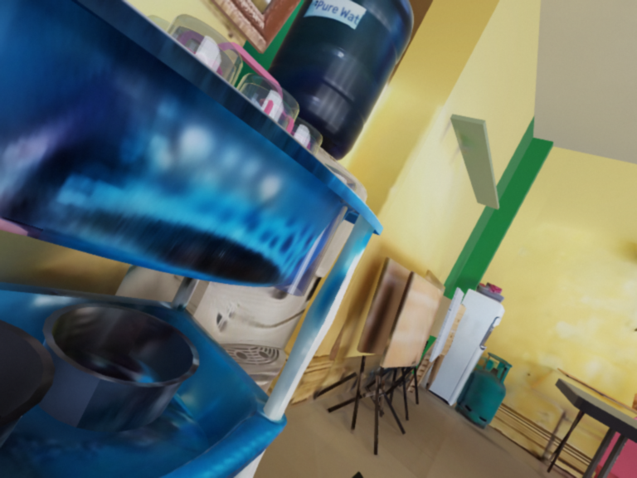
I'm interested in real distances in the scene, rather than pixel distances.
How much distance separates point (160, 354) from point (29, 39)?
425 millimetres

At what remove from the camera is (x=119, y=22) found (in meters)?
0.119

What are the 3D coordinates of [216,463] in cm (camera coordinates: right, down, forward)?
(-8.8, 19.4, 28.8)

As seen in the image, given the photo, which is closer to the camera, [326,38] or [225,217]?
[225,217]

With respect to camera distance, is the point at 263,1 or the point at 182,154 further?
the point at 263,1

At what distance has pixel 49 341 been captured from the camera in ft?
1.076

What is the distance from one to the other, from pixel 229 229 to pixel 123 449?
0.931 feet

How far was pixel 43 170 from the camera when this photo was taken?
0.154 metres

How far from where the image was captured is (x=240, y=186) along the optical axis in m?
0.214

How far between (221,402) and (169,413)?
0.205 feet

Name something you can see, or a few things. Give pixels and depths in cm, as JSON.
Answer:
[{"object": "dark grey pot", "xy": [150, 360], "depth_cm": 46.8}]

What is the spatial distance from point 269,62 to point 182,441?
1.327 metres

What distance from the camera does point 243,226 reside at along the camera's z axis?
9.17 inches

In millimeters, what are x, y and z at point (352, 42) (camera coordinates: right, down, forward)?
(67, -392, 668)

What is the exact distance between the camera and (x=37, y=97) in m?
0.143

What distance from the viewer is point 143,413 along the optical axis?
1.170ft

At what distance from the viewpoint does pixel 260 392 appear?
0.429 metres
